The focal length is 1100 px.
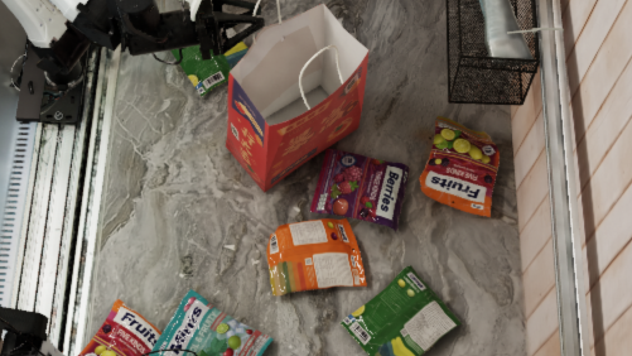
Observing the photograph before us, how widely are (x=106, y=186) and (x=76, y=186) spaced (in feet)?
0.173

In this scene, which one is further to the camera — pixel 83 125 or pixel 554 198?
pixel 83 125

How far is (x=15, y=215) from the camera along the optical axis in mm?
1864

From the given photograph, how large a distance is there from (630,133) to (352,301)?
613mm

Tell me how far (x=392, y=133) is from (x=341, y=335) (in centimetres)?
37.8

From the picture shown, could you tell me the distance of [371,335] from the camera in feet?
5.806

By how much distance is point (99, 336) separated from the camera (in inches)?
68.94

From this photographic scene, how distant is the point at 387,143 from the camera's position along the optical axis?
6.372 feet

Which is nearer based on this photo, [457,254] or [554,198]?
[554,198]

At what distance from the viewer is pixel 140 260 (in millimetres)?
1836

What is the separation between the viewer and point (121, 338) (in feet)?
5.716

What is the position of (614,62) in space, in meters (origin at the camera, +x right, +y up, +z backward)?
(0.375, 0.146, -1.423)

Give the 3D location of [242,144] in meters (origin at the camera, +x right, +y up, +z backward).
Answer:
(-0.121, 0.055, -1.813)

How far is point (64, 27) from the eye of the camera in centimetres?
182.3

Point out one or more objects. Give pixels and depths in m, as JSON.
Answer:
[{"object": "teal snack bag", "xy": [188, 325], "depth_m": 1.751}, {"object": "orange snack bag", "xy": [318, 250], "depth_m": 1.821}, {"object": "red paper bag", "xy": [309, 101], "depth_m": 1.969}, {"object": "silvery plastic packet", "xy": [498, 0], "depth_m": 1.640}]

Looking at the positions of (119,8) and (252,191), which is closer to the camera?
(119,8)

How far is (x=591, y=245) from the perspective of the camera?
1.497 meters

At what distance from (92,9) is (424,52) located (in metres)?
0.654
